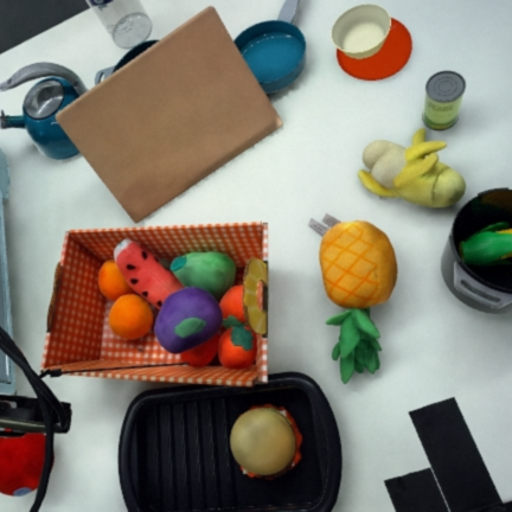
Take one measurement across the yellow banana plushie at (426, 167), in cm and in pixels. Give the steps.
Real size ≈ 11.5 cm
Opposite edges: (362, 152), (462, 176)
Size in the image = √((462 - 362)² + (176 - 152)²) = 103 px
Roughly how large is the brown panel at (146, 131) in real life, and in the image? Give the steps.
Real size ≈ 25.0 cm
Opposite edges: (92, 168), (247, 64)
Size in the image = √((247 - 92)² + (168 - 64)²) = 187 px
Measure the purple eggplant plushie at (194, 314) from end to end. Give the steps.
Real size ≈ 7.9 cm
Opposite edges: (155, 334), (217, 303)
Size in the image = √((217 - 155)² + (334 - 303)²) = 69 px
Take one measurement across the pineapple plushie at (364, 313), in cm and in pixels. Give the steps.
Real size ≈ 16.8 cm
Opposite edges: (348, 221), (374, 371)
Size in the image = √((374 - 348)² + (371 - 221)²) = 152 px
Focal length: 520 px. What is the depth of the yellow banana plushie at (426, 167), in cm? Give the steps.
Distance from the camera = focal length × real size / size in the image = 520 × 11.5 / 103 = 58.1 cm
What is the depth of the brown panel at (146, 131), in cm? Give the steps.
Distance from the camera = focal length × real size / size in the image = 520 × 25.0 / 187 = 69.5 cm
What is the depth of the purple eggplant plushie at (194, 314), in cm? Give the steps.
Distance from the camera = focal length × real size / size in the image = 520 × 7.9 / 69 = 59.5 cm
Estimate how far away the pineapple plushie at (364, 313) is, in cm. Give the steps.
Distance from the camera = focal length × real size / size in the image = 520 × 16.8 / 152 = 57.5 cm
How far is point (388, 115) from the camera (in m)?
0.689
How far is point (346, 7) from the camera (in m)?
0.766
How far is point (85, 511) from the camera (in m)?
0.632
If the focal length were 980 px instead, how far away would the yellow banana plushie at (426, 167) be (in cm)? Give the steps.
Distance from the camera = focal length × real size / size in the image = 980 × 11.5 / 103 = 109.4 cm
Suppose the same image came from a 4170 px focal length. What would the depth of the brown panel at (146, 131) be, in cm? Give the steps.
Distance from the camera = focal length × real size / size in the image = 4170 × 25.0 / 187 = 557.5 cm
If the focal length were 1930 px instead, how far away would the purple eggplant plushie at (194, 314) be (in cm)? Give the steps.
Distance from the camera = focal length × real size / size in the image = 1930 × 7.9 / 69 = 221.0 cm
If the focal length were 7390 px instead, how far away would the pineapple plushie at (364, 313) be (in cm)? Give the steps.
Distance from the camera = focal length × real size / size in the image = 7390 × 16.8 / 152 = 816.8 cm
